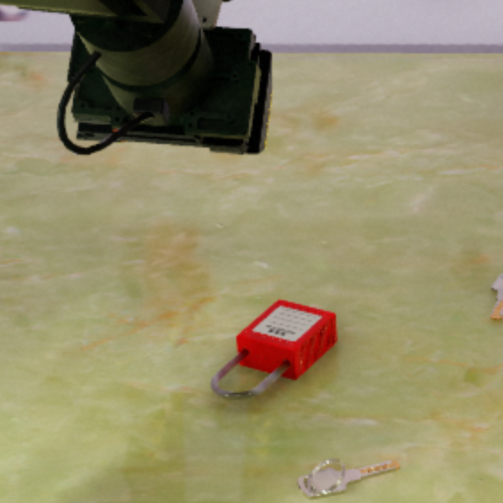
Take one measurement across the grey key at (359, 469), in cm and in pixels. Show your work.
Actual size ≈ 5.1 cm
Edge pixels: (298, 485), (395, 461)
Apparent size = √((395 - 298)² + (485 - 461)²) = 100 px
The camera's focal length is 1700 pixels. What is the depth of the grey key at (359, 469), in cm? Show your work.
Depth = focal length × actual size / apparent size = 1700 × 5.1 / 100 = 86.7 cm
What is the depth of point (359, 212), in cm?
109.3
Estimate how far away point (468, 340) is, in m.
0.946
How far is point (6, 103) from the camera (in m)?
1.312
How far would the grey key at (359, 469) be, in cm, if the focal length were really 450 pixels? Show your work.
Depth = focal length × actual size / apparent size = 450 × 5.1 / 100 = 22.9 cm
